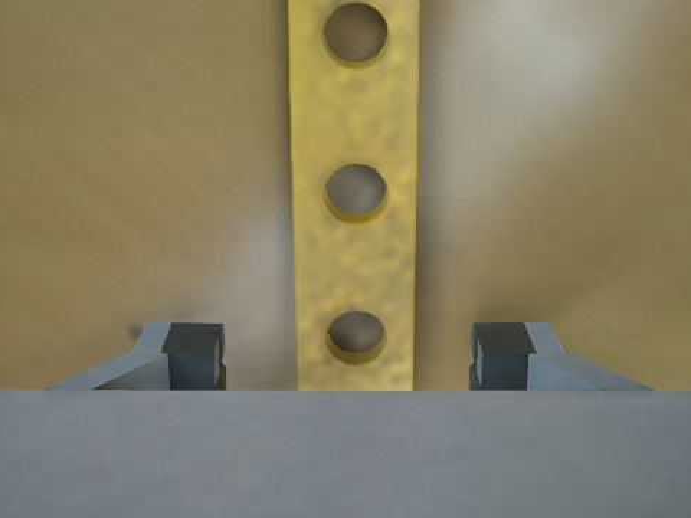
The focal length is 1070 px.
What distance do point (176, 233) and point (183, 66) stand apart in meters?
0.033

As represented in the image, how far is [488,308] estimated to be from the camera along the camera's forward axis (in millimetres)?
218

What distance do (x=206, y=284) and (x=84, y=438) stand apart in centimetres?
7.7

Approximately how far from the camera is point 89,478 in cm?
13.2

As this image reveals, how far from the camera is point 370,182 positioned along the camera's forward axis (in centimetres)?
20.9

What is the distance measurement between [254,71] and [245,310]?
4.9 cm

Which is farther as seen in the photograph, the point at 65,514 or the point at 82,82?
the point at 82,82

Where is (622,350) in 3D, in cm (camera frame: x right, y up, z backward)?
(5.7, -1.9, -22.1)

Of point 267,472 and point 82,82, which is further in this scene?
point 82,82

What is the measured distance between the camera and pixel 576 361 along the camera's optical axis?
0.184m

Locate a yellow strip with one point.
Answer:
(331, 252)

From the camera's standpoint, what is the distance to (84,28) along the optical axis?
198mm

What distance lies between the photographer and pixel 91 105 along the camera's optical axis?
20.3cm

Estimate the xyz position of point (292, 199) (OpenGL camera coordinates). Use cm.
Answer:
(-1.0, 1.1, -20.4)

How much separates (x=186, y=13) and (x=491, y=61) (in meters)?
0.058

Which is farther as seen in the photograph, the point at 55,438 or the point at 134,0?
the point at 134,0

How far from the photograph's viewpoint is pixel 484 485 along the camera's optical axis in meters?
0.130

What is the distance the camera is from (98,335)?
0.719 feet
